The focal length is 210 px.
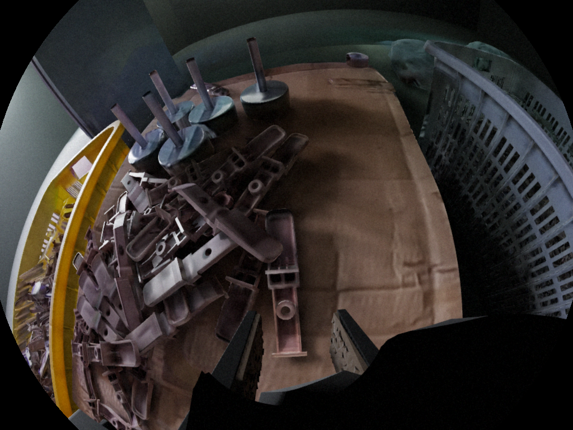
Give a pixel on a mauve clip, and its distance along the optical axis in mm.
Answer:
(284, 294), 125 mm

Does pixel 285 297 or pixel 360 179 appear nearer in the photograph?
pixel 285 297

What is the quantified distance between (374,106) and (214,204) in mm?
213

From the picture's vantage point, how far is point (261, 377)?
105 mm

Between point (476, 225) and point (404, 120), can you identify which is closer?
point (404, 120)

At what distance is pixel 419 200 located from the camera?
0.481ft

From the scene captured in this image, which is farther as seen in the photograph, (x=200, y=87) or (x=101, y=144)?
(x=101, y=144)

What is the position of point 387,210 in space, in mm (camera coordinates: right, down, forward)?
(81, -4, 151)

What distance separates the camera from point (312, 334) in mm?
117

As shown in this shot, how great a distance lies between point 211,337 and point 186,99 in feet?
1.226

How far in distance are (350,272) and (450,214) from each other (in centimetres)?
49.3

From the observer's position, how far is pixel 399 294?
11.8 cm

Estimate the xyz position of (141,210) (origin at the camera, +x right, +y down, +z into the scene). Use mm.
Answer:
(-147, -4, 173)

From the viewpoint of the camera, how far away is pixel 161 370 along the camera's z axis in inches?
4.34

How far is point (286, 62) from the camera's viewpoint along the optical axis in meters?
1.087

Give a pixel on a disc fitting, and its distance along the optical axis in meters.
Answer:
[149, 149], 0.199 meters

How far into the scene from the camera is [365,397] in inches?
0.47

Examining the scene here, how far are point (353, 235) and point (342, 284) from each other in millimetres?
38

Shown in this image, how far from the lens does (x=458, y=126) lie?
0.455m
